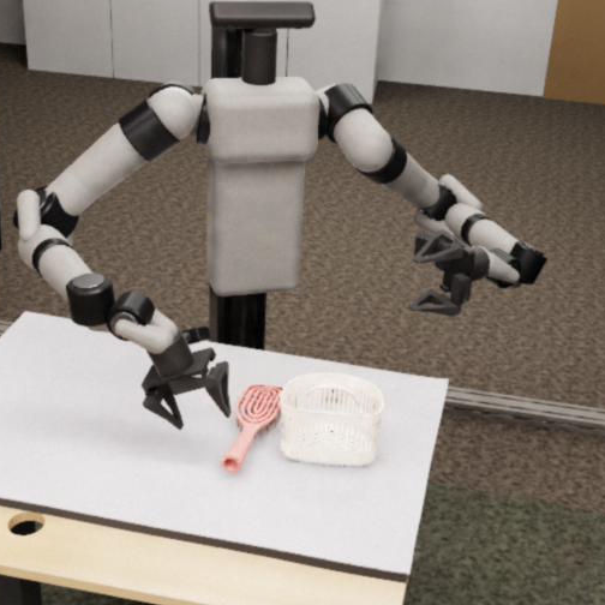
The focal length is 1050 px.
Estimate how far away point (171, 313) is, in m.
3.355
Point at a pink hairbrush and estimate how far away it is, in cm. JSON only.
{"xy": [232, 460], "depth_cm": 160.8}
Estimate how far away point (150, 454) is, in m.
1.632
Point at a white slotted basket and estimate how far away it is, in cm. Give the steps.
Pixel: (300, 453)
Opposite edges: (281, 414), (380, 422)
Apparent size = sqrt((380 - 281)**2 + (422 - 414)**2) = 99 px
Physical size ~ 15.3 cm
Depth = focal length * physical size / apparent size = 1050 * 15.3 / 99 = 162.3 cm
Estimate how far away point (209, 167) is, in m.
1.909
